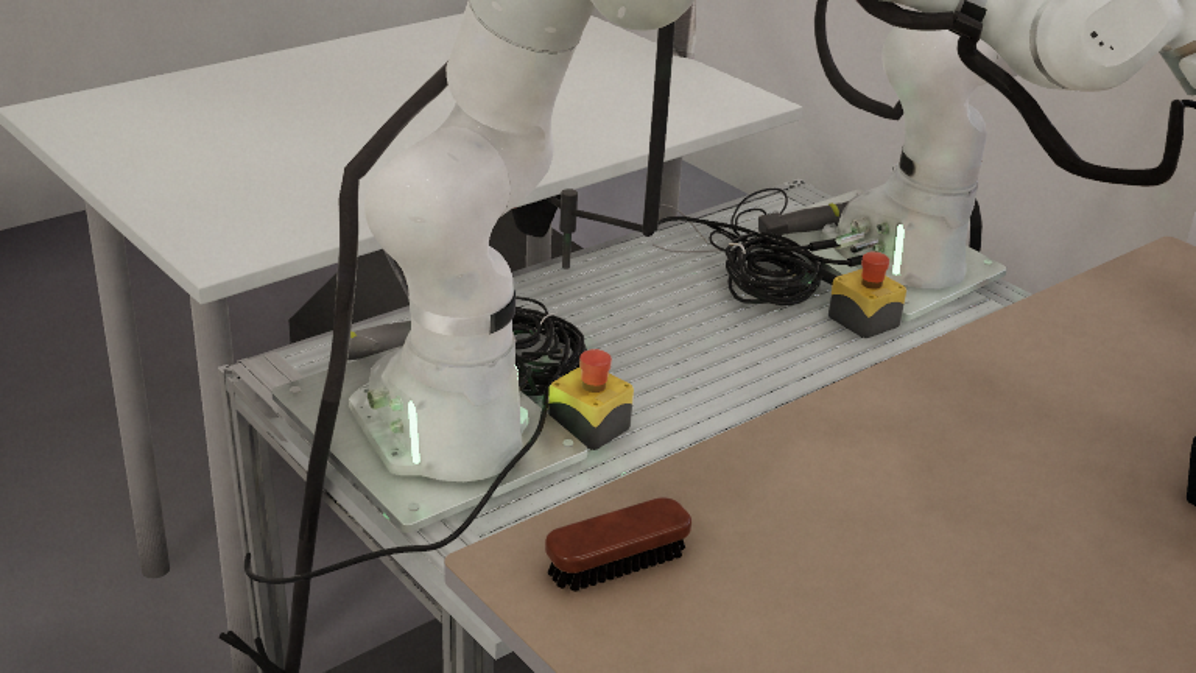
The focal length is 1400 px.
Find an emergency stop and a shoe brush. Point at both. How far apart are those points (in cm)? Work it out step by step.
Emergency stop: pixel (583, 390), depth ≈ 166.5 cm
Shoe brush: pixel (573, 544), depth ≈ 124.2 cm
Offset in the image plane ≈ 12.1 cm
Depth offset = 166.5 − 124.2 = 42.3 cm
Total distance = √(offset in the image plane² + depth offset²) = √(12.1² + 42.3²) = 44.0 cm
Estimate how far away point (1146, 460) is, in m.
1.469
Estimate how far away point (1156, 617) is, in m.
1.256
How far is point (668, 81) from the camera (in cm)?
177.7
